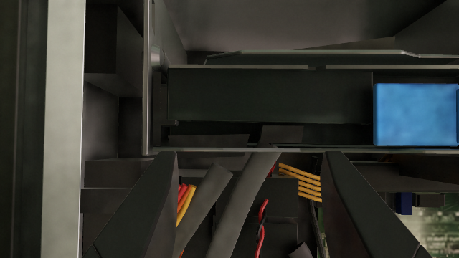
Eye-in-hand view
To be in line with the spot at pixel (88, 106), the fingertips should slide 2.9 inches left.
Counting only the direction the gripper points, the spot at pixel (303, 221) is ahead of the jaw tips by 4.2 inches.
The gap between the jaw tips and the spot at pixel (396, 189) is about 6.0 inches.
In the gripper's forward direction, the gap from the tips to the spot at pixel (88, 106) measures 4.1 inches.
